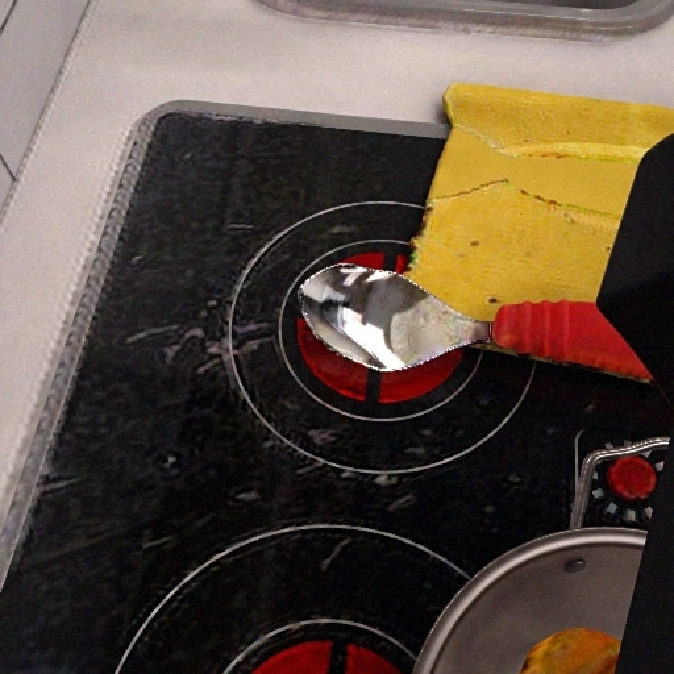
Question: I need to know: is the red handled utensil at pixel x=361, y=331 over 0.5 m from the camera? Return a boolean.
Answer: false

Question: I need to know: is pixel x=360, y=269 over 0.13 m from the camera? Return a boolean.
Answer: true

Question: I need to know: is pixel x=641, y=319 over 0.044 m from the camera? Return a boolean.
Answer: true

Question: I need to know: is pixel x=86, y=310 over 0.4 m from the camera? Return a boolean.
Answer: false

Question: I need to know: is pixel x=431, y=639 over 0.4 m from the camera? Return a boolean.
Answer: false

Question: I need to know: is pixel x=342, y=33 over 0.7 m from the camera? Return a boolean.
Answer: false

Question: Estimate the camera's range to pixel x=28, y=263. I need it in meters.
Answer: About 0.242 m from the camera.

